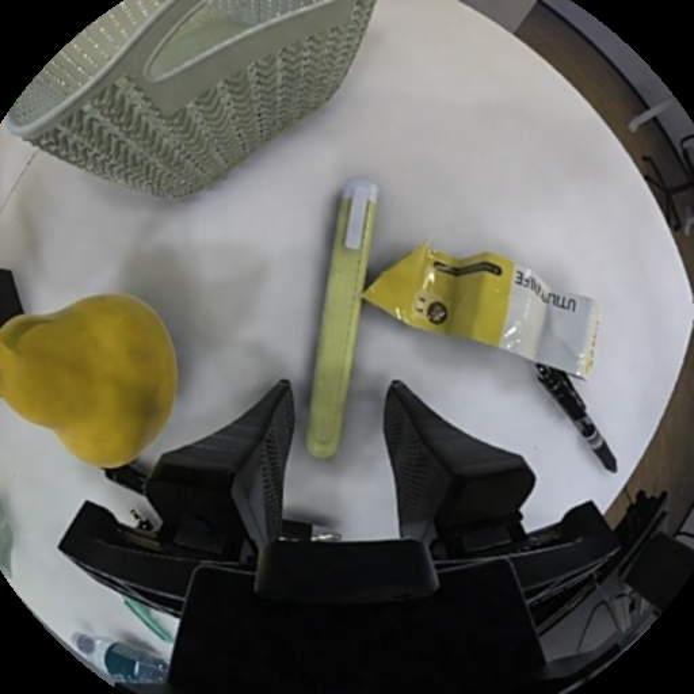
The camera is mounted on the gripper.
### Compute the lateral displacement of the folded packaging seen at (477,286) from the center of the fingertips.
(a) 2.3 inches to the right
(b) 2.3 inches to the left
(a)

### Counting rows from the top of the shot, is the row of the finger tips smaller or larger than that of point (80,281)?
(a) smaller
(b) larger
(b)

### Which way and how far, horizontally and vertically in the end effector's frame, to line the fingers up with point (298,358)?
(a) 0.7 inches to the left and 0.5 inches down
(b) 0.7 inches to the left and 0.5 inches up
(b)

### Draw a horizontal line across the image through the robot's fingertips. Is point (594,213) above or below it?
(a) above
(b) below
(a)

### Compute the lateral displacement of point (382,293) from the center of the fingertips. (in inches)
0.7 inches to the right

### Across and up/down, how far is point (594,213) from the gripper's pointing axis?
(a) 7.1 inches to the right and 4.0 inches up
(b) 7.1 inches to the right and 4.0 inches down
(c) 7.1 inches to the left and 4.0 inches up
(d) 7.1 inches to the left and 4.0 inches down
(a)

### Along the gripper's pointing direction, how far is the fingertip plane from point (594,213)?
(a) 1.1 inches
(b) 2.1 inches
(b)

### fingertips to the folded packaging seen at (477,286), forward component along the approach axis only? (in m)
0.006 meters

